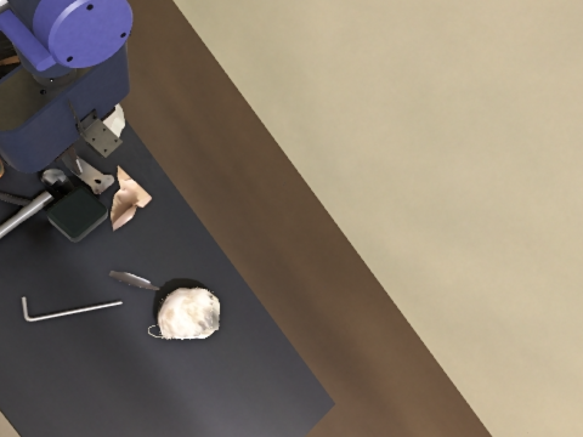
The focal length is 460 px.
When you look at this picture and think about how far things are from the camera, which would you say is nearer, the surface at (564, 367) or the dark block at (71, 216)?
the surface at (564, 367)
Need depth of the white cotton wad at (180, 316) from the camera. No need to be exact.
59 centimetres
How far from the camera would you say the surface at (137, 243) is? No need to be exact.
63 centimetres
How far does the camera sit from the surface at (558, 177)? No need to be exact.
31 centimetres
depth of the surface at (292, 97)
No need to be exact.
49 centimetres
